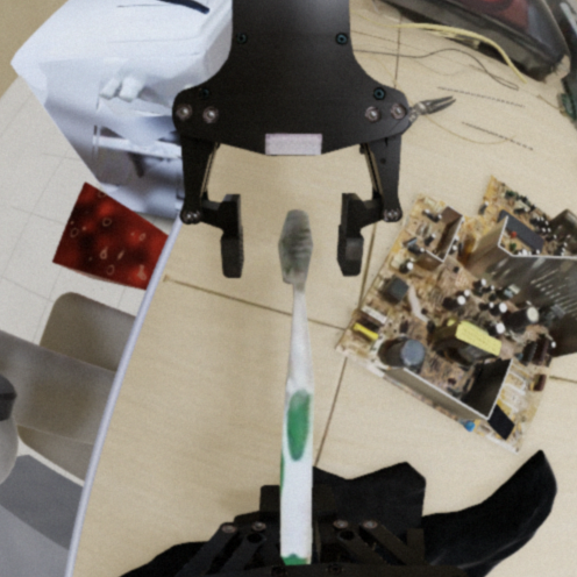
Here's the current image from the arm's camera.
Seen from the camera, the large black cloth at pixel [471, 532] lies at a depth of 21.3 cm.
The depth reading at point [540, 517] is 20.2 cm.
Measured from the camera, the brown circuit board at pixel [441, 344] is 26.1 cm away.
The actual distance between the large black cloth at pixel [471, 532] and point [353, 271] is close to 25.5 cm.
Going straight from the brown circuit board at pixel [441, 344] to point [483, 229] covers 13.4 cm.
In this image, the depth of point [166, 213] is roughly 114.9 cm.
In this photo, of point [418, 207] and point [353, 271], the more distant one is point [418, 207].
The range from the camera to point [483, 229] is 30.7 cm.
